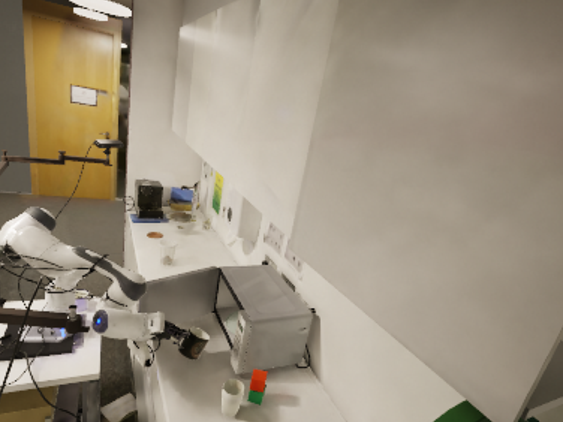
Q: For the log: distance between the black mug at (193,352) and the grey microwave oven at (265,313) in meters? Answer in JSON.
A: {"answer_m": 0.31}
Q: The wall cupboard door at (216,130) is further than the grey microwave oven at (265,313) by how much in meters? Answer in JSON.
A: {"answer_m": 0.42}
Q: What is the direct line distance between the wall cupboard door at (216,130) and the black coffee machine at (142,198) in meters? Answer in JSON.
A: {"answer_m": 1.25}
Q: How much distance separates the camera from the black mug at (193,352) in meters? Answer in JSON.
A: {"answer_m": 1.32}
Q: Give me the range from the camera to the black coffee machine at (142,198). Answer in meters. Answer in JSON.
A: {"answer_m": 2.71}
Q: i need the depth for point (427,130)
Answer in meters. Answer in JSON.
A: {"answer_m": 0.59}
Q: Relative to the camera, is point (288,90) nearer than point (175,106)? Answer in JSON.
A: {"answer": true}
